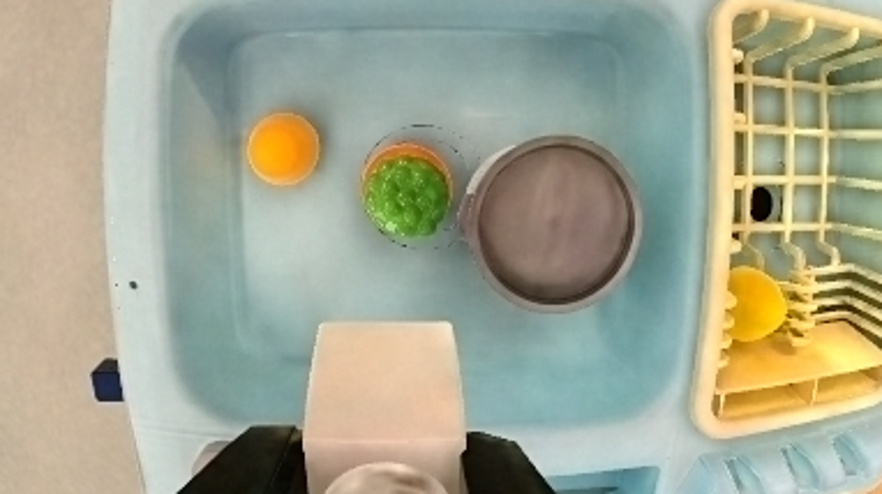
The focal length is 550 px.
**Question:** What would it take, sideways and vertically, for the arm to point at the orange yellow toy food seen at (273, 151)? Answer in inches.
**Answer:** Left: 2.0 in, then up: 2.5 in

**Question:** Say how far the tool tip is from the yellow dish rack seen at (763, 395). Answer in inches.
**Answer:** 8.1 in

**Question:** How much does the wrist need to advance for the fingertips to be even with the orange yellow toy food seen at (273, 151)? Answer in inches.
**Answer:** 4.6 in

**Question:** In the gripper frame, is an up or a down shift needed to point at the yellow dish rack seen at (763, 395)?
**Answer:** Down

